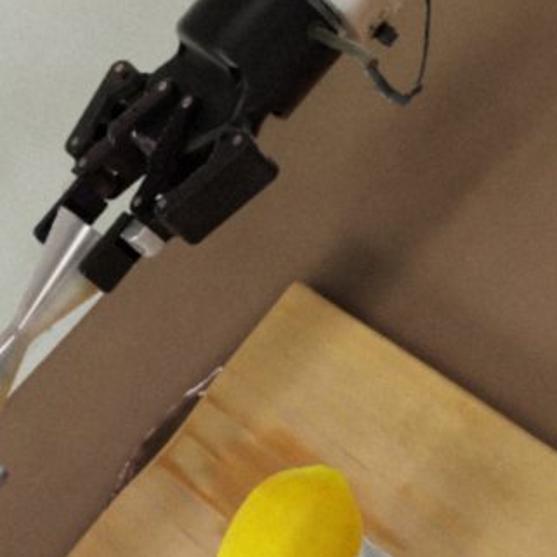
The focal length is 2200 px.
1. If you stretched a string from the silver metal jigger at pixel (65, 290) straight to the spot at pixel (377, 2), how long would it be? Use meters. Digits only.
0.211
2. Say the depth of the spot at pixel (278, 155). Use meters. Digits only.
1.405
3. What distance separates the spot at pixel (290, 13) from the yellow lemon at pixel (297, 545)? Use meters. Digits only.
0.261
4. How much more distant from the viewpoint is the spot at pixel (531, 115) than the yellow lemon at pixel (297, 545)? Use meters. Digits only.
0.250
5. How far apart, point to point, are the spot at pixel (103, 98) and the spot at pixel (531, 115)? Use meters. Digits only.
0.274
6. how far away is the silver metal jigger at pixel (65, 290) from the camera in this shot
Use meters. Digits only.
1.096
7. distance from camera to the spot at pixel (377, 2)? Use meters. Digits only.
1.098
